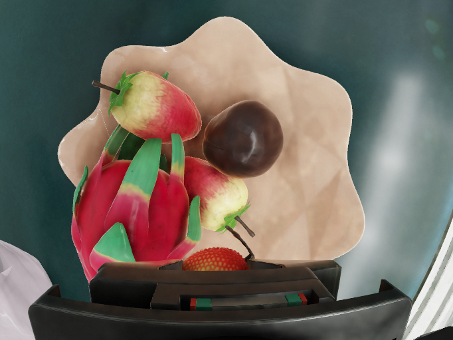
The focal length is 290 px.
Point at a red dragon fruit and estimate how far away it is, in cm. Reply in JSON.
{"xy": [142, 209], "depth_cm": 17.7}
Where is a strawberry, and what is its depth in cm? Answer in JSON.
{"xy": [161, 114], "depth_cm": 19.7}
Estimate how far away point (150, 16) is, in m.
0.28
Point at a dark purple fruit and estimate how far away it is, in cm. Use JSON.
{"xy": [254, 132], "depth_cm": 18.5}
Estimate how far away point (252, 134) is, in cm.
18.5
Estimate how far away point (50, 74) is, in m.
0.32
